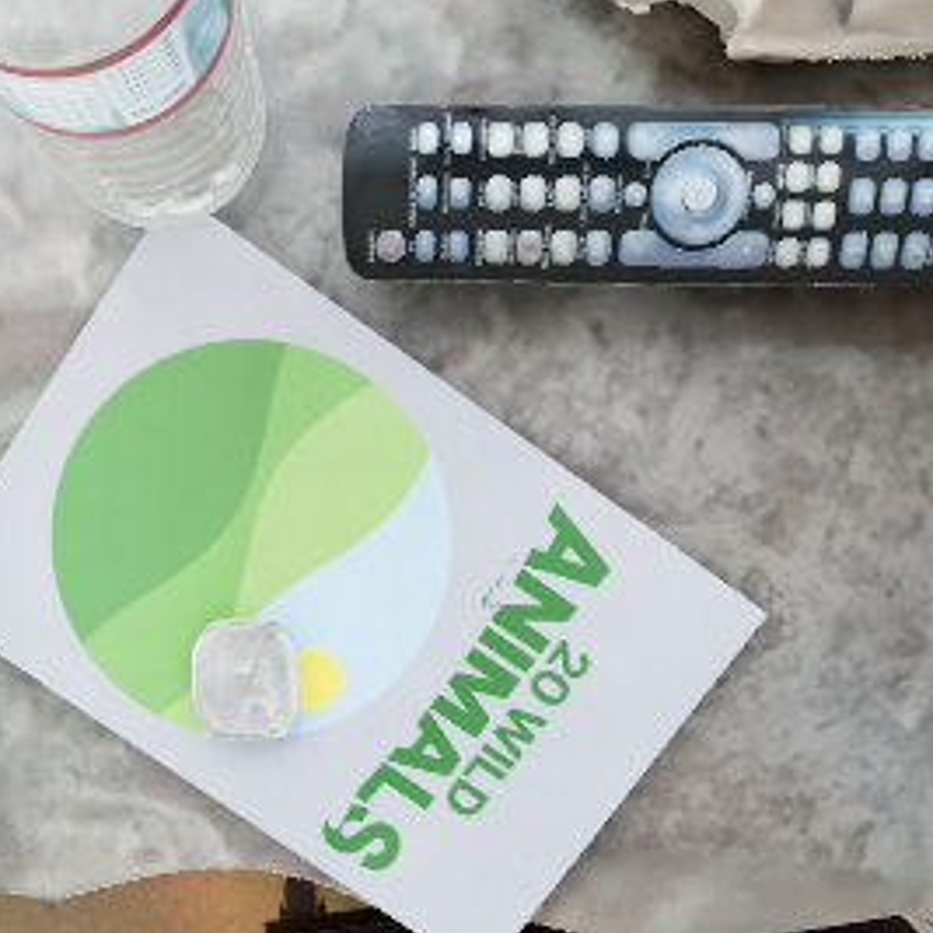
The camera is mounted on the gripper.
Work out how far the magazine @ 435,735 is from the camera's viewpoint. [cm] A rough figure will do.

37 cm

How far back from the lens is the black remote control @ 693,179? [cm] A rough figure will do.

31 cm

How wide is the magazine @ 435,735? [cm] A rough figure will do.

15 cm

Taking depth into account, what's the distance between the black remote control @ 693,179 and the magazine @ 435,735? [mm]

182 mm

